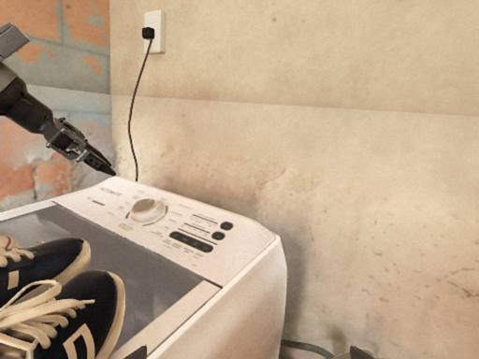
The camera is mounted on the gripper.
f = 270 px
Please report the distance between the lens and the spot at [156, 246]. About 50.2 cm.
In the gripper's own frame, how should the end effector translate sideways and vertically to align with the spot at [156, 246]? The in-plane displacement from the gripper axis to the spot at [156, 246] amounts to 15.6 cm left and 2.4 cm down.
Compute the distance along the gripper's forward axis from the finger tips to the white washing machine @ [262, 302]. 30.8 cm ahead.
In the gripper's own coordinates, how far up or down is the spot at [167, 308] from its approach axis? In the end effector's frame, the vertical correction needed to align with the spot at [167, 308] is 7.7 cm down.
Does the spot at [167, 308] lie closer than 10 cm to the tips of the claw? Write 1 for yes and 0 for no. 0
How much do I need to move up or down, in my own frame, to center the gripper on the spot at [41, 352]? Looks like 4.9 cm down.
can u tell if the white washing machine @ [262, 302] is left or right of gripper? Easy: right.
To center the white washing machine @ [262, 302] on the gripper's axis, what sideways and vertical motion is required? It's 3.4 cm right and 10.8 cm down in the gripper's frame.
